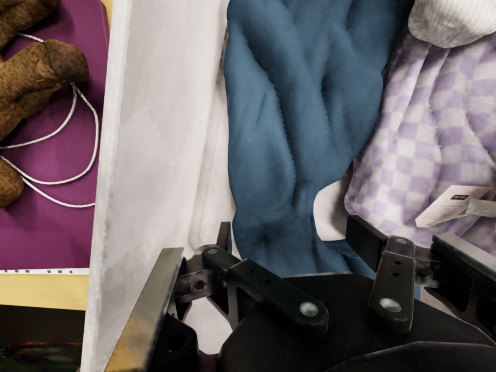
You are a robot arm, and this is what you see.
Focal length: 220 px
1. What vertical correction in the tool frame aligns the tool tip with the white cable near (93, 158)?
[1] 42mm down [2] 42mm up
[2]
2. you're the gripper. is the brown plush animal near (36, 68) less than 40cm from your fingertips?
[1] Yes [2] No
[1]
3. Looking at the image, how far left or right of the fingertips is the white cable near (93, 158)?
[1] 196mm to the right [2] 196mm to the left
[2]
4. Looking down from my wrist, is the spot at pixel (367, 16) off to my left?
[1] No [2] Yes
[1]
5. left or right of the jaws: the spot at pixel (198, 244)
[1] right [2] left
[2]
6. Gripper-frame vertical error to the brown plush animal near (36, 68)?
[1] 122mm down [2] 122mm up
[2]
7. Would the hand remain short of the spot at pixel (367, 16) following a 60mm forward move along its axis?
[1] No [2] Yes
[1]
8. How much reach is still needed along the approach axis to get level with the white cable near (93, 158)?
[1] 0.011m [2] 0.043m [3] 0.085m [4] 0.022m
[3]
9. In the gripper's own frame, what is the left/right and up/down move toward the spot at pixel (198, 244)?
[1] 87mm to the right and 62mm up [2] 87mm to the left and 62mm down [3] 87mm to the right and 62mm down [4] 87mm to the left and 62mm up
[2]
